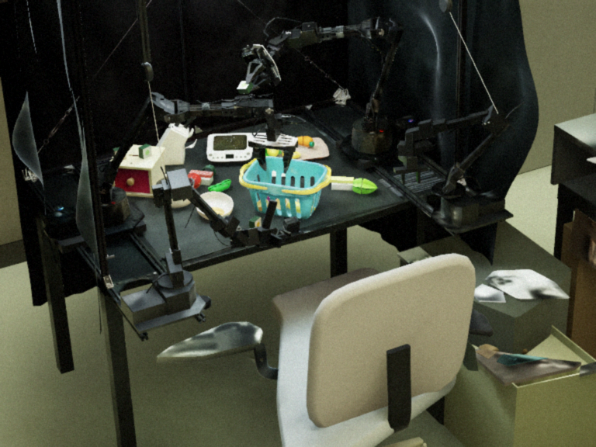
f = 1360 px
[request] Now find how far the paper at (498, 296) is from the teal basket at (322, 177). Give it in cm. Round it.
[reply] 66 cm
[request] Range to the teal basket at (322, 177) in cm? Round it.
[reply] Estimated at 416 cm.
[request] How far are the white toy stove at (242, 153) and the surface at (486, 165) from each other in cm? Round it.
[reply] About 82 cm, straight-line.
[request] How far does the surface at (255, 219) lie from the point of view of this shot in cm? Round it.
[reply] I'd say 413 cm.
